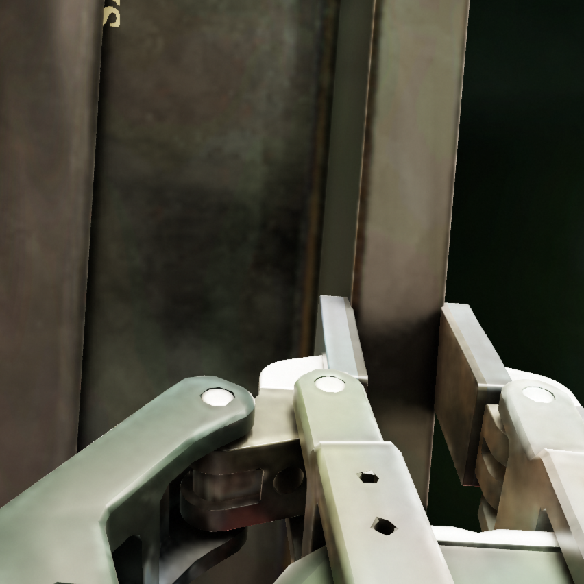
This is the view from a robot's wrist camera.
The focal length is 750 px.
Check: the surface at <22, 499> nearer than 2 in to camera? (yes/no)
no
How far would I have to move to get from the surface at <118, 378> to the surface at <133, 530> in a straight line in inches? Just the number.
4.4
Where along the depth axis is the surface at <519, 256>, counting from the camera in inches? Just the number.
10.2
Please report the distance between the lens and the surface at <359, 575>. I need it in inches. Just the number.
3.2
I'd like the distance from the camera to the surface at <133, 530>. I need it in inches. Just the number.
3.9
